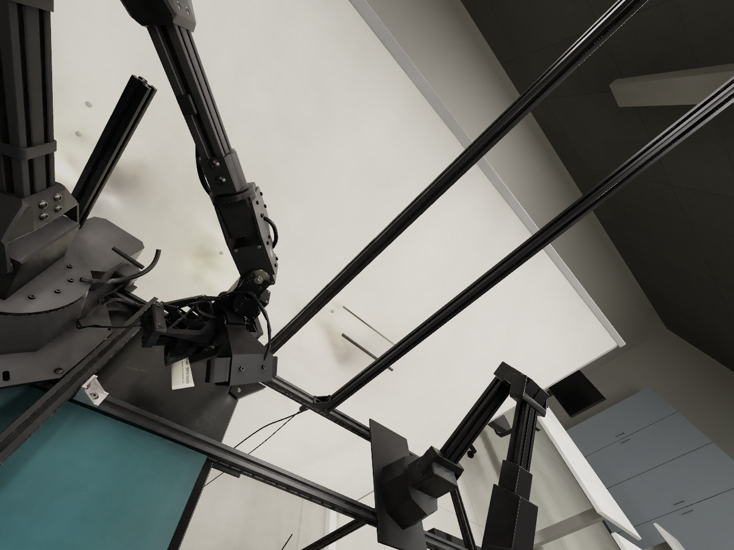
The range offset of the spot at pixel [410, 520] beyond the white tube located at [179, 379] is 13.7 centimeters.
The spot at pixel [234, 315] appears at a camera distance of 37.4 centimeters.
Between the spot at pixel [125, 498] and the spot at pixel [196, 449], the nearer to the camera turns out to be the spot at pixel [125, 498].
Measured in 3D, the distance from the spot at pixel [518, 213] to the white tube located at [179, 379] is 74.1 centimeters.
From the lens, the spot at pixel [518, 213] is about 66.6 centimeters away.
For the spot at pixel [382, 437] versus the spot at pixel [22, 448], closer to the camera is the spot at pixel [22, 448].
